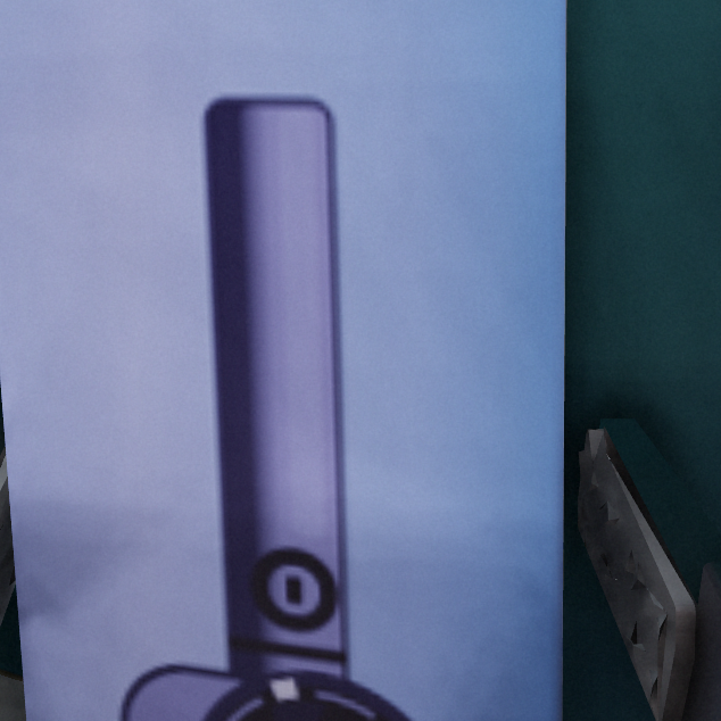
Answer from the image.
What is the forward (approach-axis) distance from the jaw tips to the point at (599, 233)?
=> 20 millimeters along the approach axis.
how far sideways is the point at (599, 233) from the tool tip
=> It's 40 millimeters to the right.
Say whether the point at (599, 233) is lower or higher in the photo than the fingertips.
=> The point at (599, 233) is higher in the photo.
